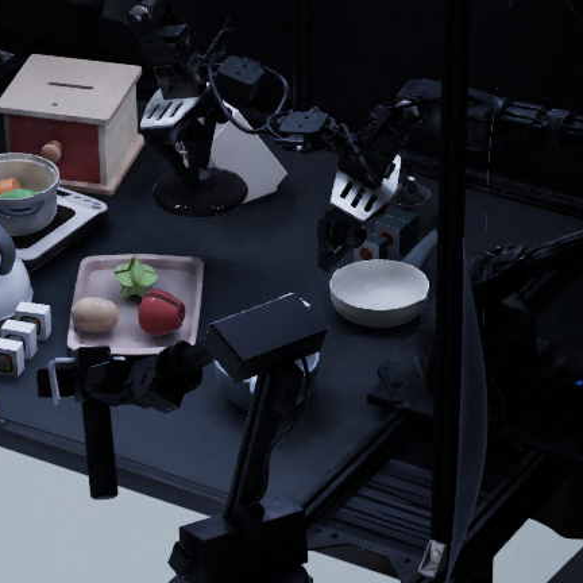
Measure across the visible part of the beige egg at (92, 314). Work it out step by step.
Real span ~ 5.5 cm
Edges: (71, 314), (118, 314)
Span in the image = 118 - 71 = 47 px
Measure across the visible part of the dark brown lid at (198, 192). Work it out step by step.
Real span ~ 11.4 cm
Edges: (152, 198), (248, 186)
Span in the image = sqrt((248 - 152)**2 + (198 - 186)**2) = 97 px
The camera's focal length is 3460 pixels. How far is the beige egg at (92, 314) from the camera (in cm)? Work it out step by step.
Depth = focal length * real span / span in the image = 3460 * 5.5 / 47 = 404.9 cm
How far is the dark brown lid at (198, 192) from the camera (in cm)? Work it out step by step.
Depth = focal length * real span / span in the image = 3460 * 11.4 / 97 = 406.6 cm
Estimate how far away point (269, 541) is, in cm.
344.0
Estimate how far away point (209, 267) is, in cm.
415.3
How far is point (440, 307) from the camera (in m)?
3.44
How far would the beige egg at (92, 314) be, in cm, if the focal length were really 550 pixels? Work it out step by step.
Depth = focal length * real span / span in the image = 550 * 5.5 / 47 = 64.4 cm
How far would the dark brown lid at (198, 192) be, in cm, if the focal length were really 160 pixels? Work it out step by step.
Depth = focal length * real span / span in the image = 160 * 11.4 / 97 = 18.8 cm
